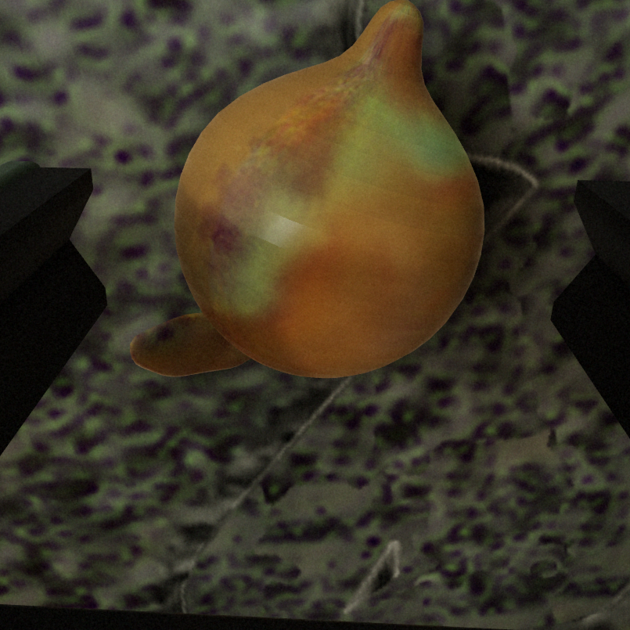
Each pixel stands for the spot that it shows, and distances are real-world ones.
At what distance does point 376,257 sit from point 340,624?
0.209ft

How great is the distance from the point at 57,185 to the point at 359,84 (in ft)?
0.142

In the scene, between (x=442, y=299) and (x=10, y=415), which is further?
(x=442, y=299)

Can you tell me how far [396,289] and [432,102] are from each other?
0.101 feet

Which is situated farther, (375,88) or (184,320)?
(184,320)

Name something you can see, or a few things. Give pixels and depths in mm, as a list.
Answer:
- onion [331, 265]: 85 mm

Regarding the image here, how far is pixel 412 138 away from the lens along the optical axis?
8.8 centimetres

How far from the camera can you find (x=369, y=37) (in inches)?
3.72

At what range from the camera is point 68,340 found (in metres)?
0.084

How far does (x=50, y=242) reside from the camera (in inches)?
3.24

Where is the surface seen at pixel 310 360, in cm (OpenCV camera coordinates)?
(-0.1, 0.7, 9.6)

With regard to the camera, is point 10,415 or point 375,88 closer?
point 10,415

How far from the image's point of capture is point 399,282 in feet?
0.289

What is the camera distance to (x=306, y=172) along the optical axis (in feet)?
0.275

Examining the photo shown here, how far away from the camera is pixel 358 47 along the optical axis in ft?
0.313

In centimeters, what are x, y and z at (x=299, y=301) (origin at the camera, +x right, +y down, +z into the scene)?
(-0.2, -0.2, 8.8)

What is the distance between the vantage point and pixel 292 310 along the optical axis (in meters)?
0.089
